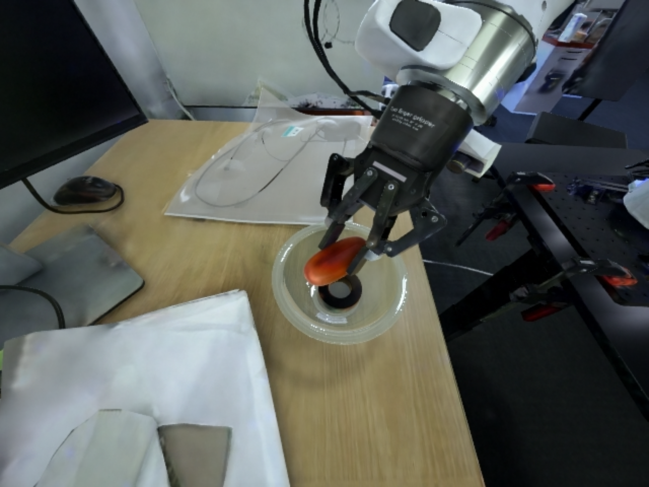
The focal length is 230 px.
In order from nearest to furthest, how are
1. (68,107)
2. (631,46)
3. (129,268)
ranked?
(68,107) → (129,268) → (631,46)

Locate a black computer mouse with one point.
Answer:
(73, 192)

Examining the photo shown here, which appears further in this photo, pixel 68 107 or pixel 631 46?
pixel 631 46

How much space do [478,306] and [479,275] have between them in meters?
0.64

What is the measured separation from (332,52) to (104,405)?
902 mm

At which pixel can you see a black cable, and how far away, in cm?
(43, 293), 29.2 cm

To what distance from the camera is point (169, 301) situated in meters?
0.34

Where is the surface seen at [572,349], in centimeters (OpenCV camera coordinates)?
(108.3, 46.3, 98.9)

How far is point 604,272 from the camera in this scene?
330 mm

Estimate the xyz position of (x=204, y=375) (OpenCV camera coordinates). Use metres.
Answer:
(-0.136, 0.150, 0.256)

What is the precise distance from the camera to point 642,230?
40.6 centimetres

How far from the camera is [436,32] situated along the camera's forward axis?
15.2cm

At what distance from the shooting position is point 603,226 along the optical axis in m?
0.41

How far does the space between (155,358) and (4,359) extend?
121 millimetres

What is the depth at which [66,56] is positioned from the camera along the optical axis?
0.24 meters

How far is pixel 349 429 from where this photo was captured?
260 mm

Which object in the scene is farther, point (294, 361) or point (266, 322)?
point (266, 322)

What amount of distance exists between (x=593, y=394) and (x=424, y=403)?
1192 mm

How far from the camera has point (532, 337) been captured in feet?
3.33
